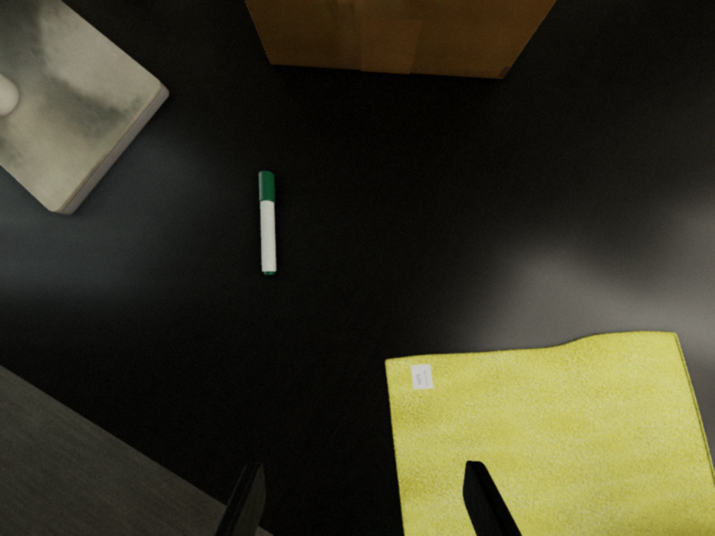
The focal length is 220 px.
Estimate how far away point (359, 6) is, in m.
0.237
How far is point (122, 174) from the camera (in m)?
0.301
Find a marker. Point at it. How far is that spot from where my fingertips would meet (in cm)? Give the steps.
Where the fingertips would meet: at (363, 447), depth ~ 10.6 cm
Marker: at (268, 261), depth ~ 27.1 cm
Ahead = object depth - fingertip depth = 27.1 - 10.6 = 16.5 cm
Right of the fingertips ~ -11.3 cm
Down from the fingertips ~ -9.5 cm
Distance = sqrt(ahead**2 + right**2 + down**2) = sqrt(16.5**2 + (-11.3)**2 + (-9.5)**2) = 22.1 cm
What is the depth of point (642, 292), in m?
0.279
